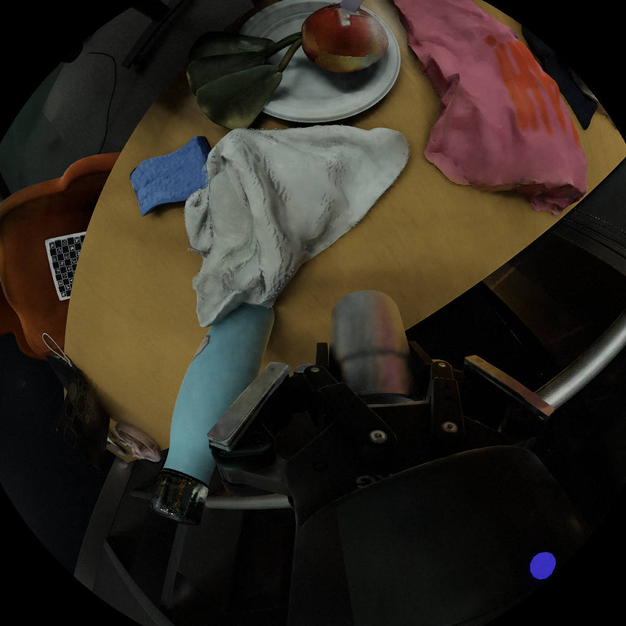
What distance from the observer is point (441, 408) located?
78mm

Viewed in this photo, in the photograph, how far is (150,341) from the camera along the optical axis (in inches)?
14.75

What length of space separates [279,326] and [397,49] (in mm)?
377

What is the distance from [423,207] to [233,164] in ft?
0.670

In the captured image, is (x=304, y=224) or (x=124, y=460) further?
(x=124, y=460)

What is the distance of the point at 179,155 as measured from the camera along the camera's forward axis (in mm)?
198

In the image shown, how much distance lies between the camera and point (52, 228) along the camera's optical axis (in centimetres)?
34.3

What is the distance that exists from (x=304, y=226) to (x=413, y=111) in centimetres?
17.8

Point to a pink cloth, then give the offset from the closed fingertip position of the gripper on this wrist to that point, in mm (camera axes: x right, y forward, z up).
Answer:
(491, 136), offset (144, -15, 209)

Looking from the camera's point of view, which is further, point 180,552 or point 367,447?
point 180,552

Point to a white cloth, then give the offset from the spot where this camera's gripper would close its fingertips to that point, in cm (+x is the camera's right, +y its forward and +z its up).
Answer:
[244, 250], offset (-10.7, 6.7, 9.2)

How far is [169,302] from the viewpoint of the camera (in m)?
0.326

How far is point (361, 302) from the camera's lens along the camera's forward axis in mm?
159

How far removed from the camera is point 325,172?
7.96 inches

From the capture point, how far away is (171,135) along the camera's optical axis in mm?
199

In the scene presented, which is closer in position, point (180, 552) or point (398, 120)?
point (398, 120)

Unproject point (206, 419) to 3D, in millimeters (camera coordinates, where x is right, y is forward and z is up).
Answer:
(-78, 156, -78)

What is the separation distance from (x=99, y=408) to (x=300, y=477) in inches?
34.62

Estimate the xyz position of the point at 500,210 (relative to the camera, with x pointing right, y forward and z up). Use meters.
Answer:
(0.239, 0.228, 0.130)
